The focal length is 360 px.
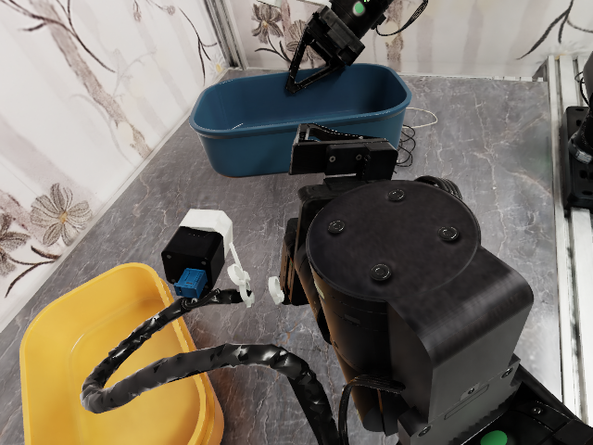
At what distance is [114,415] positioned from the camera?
39.5 cm

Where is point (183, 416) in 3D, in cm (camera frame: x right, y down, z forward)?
(-12.1, 20.8, 38.3)

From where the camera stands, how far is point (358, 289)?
4.25 inches

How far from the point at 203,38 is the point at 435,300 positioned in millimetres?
960

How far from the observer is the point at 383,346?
0.400ft

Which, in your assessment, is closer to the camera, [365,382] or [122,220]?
[365,382]

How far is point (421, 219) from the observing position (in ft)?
0.404

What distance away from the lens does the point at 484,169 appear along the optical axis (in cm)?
56.5

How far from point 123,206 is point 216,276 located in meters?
0.504

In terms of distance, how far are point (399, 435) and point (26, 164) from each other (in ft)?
2.170

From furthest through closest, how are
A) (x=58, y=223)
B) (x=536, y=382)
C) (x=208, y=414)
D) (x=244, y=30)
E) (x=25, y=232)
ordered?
(x=244, y=30), (x=58, y=223), (x=25, y=232), (x=208, y=414), (x=536, y=382)

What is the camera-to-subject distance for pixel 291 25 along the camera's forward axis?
86.2 centimetres

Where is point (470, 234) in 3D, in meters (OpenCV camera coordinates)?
(0.055, 0.004, 0.114)

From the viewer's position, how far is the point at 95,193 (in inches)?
26.85

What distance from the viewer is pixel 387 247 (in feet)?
0.385

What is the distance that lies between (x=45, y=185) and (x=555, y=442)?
0.712 m

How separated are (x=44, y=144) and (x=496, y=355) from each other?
2.284ft

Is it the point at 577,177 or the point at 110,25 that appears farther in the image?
the point at 110,25

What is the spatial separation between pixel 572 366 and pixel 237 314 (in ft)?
1.256

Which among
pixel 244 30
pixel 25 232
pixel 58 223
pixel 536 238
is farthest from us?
pixel 244 30

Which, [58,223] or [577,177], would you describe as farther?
[58,223]

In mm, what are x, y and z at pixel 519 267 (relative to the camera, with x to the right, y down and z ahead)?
(283, 57, 454)

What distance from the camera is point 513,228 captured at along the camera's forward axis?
0.490 meters
